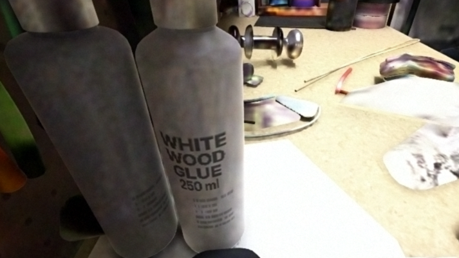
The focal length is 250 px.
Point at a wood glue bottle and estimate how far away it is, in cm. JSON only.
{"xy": [170, 64], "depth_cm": 10.0}
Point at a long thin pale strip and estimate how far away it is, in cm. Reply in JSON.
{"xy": [364, 58], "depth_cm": 53.2}
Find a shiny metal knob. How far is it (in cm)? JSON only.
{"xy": [296, 40], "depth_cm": 47.8}
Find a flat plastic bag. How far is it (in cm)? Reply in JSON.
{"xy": [427, 161], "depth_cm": 25.8}
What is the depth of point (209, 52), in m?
0.103
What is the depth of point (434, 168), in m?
0.252
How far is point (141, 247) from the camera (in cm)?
17.2
